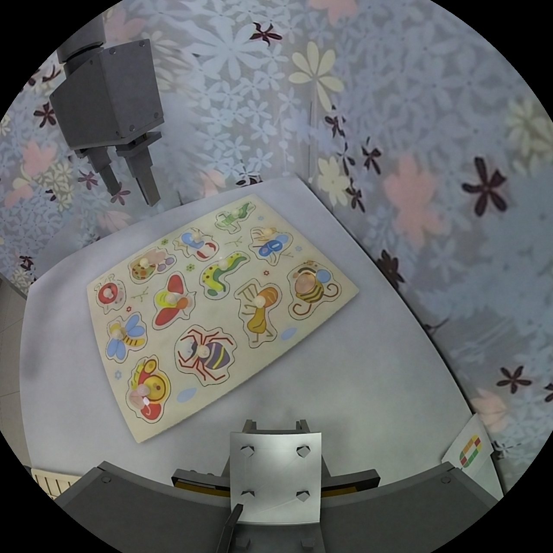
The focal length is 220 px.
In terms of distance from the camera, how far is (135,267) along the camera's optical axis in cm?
25.5

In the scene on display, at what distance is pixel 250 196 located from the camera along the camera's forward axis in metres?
0.344

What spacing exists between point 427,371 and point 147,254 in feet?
1.284

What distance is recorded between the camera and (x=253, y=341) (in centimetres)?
21.0

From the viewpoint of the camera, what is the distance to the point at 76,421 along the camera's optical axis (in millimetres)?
136

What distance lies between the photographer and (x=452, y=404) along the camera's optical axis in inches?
6.59

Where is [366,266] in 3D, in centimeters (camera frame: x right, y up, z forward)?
(12.1, 1.3, 27.7)

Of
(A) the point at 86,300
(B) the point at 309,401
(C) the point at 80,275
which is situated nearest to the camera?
(B) the point at 309,401

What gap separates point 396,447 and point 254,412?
15.3 cm

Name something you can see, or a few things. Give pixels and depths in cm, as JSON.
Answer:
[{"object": "white pattern card", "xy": [466, 433], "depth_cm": 14.2}, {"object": "wooden puzzle board", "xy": [176, 409], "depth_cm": 16.5}]

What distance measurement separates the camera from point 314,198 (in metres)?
0.358

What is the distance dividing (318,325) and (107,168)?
31.9 centimetres

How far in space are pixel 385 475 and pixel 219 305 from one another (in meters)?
0.258

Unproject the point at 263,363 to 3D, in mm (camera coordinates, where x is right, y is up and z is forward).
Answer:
(-13, -83, 198)

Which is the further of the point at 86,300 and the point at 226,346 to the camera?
the point at 86,300

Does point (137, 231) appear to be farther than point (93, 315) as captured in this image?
Yes

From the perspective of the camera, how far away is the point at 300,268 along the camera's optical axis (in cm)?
26.3

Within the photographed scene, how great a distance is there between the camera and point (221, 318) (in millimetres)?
223
